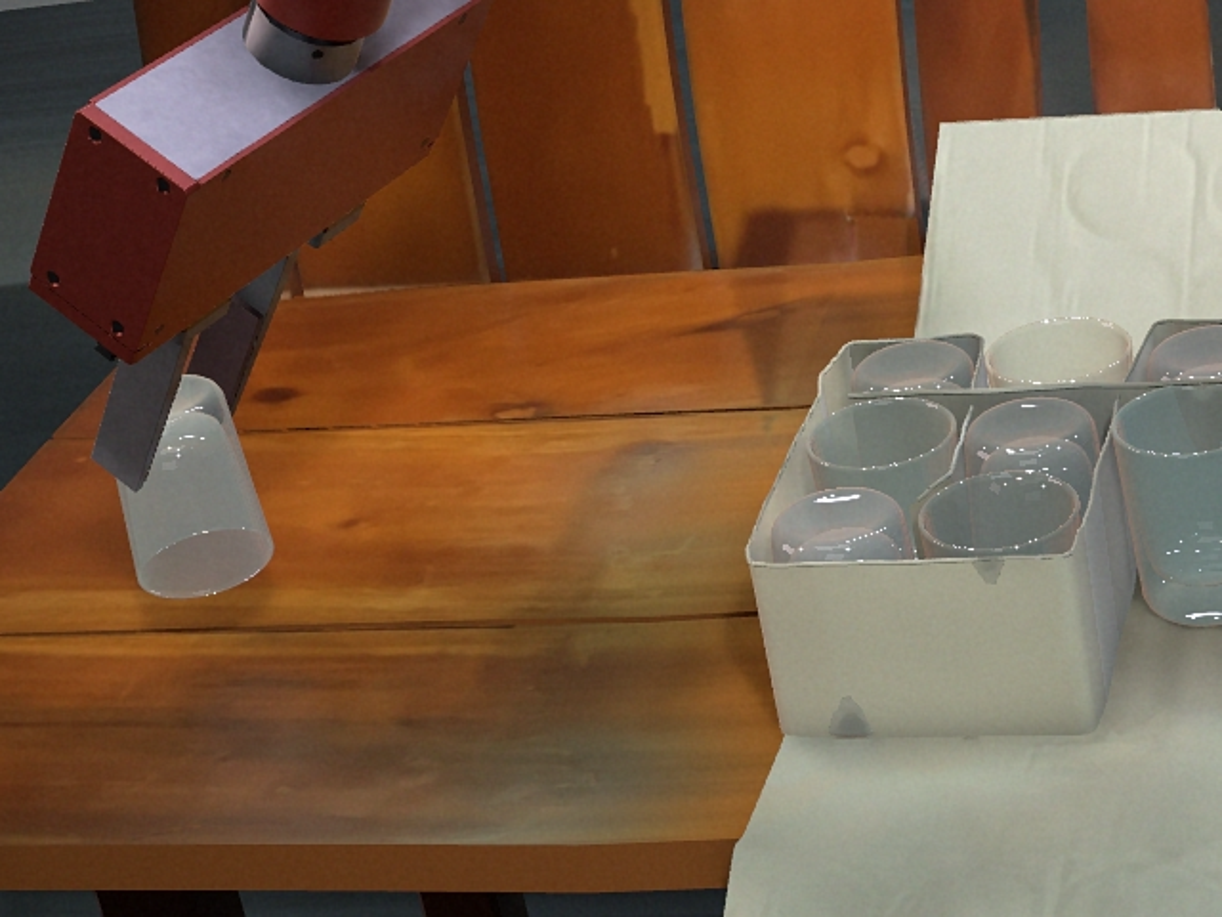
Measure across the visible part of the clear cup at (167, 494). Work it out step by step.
Real size ~ 4.5 cm
Opposite edges: (122, 509), (248, 468)
Size in the image = sqrt((248 - 122)**2 + (509 - 468)**2) = 133 px
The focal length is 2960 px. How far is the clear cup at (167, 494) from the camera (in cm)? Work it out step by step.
Depth = focal length * real size / size in the image = 2960 * 4.5 / 133 = 100.2 cm
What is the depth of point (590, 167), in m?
1.271
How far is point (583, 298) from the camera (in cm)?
127.4
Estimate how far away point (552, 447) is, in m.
1.152
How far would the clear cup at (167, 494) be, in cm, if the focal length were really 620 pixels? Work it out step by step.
Depth = focal length * real size / size in the image = 620 * 4.5 / 133 = 21.0 cm
